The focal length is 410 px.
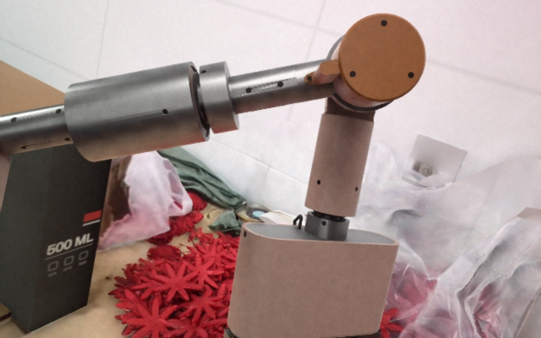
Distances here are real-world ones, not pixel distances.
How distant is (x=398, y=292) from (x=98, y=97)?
47.8 cm

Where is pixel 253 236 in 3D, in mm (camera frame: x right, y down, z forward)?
(-13, 50, 302)

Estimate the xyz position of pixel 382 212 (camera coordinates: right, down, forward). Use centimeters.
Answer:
(17.6, 6.8, 64.0)

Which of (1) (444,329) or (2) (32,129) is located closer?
(2) (32,129)

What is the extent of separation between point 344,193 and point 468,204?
43.1cm

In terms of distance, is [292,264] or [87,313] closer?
[292,264]

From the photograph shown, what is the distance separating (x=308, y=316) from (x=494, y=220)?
468 mm

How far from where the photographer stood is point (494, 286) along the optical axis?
58.4 centimetres

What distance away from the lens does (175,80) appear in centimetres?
27.7

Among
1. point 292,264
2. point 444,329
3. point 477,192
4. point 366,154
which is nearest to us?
point 292,264

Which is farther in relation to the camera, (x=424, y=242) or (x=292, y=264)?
(x=424, y=242)

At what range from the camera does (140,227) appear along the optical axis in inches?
26.67

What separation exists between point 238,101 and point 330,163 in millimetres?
88

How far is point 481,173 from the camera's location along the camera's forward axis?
0.65 metres

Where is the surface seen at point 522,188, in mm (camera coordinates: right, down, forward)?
(390, 31, 630)

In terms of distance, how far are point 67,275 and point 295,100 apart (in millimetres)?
362

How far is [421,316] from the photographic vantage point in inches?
20.37

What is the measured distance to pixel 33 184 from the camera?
0.42 meters

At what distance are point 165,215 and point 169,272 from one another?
161mm

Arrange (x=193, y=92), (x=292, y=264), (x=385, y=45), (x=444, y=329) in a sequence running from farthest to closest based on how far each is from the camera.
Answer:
1. (x=444, y=329)
2. (x=292, y=264)
3. (x=193, y=92)
4. (x=385, y=45)

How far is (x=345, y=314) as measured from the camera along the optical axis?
0.34 metres

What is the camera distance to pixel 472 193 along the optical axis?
658 mm

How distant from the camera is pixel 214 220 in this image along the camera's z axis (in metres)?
0.82
